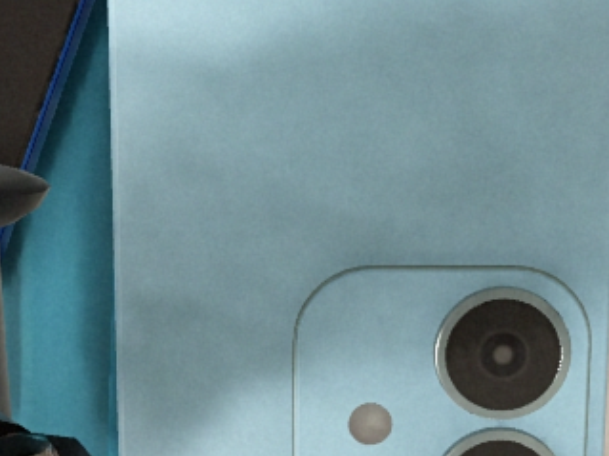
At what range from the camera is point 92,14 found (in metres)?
0.159

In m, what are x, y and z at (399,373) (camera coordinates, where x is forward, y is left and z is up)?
(0.158, -0.014, -0.022)

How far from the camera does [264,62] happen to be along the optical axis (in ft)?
0.491

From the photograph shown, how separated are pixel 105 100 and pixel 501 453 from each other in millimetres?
81

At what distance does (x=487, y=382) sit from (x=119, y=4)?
0.256 ft

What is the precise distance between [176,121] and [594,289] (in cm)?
6.7

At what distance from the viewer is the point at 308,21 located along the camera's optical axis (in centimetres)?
14.8

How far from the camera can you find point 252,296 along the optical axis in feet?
0.515

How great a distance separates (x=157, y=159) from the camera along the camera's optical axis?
153 mm

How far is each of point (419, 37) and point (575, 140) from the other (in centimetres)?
2.8

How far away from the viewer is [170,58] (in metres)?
0.150

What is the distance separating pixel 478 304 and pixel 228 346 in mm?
38

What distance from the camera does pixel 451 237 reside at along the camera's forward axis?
0.155 metres

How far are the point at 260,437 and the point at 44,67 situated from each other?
65mm

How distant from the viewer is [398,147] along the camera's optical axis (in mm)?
152

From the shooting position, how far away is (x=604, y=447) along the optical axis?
16.2 centimetres

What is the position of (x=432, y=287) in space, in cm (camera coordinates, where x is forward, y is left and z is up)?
(15.5, -1.9, -0.9)

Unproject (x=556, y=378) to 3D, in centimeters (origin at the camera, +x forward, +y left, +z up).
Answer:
(15.7, -3.8, -2.3)
